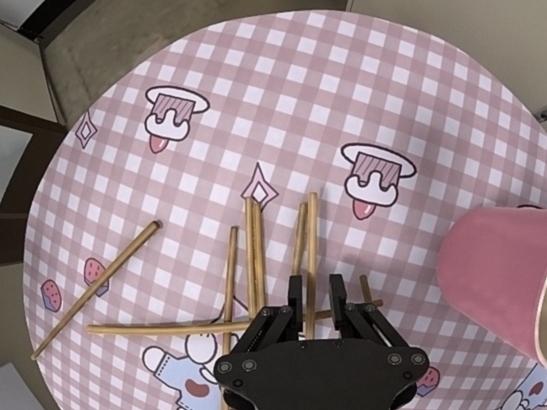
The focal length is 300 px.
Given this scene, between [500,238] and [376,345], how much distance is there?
0.301ft

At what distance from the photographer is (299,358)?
0.383ft

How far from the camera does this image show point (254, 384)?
0.106 metres

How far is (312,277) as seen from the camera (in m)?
0.183

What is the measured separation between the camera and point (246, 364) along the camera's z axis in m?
0.115

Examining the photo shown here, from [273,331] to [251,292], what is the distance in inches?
2.72

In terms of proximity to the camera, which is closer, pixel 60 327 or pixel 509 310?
pixel 509 310

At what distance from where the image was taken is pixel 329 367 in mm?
111

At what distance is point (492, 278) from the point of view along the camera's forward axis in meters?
0.128

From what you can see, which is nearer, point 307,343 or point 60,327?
point 307,343

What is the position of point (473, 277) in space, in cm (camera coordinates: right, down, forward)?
(11.4, 4.5, 14.6)

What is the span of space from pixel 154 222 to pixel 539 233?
237 mm

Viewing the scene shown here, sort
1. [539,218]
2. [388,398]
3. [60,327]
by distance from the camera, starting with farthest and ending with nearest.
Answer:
[60,327], [539,218], [388,398]

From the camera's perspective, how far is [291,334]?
13.9cm

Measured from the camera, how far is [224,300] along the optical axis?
0.208m

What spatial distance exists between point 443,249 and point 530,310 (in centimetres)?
9.9

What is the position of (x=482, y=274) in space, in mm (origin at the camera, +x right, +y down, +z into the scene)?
(114, 42, 138)

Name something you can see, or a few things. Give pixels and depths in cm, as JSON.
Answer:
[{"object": "wooden chopstick", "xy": [313, 255], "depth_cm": 18.2}]
